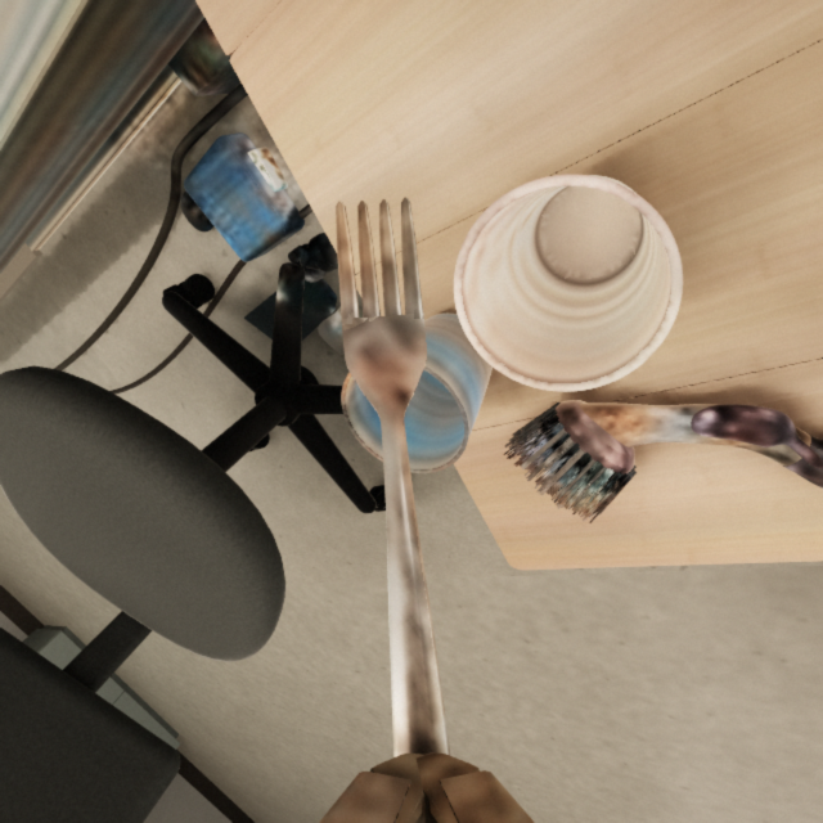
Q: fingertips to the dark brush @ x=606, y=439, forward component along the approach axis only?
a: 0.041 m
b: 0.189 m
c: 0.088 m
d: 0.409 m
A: b
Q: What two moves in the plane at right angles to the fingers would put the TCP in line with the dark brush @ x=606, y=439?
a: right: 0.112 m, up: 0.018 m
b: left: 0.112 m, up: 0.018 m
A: a
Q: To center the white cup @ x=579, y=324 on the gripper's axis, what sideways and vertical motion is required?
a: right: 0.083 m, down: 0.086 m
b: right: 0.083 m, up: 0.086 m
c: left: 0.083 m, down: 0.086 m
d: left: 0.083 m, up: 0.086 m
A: b
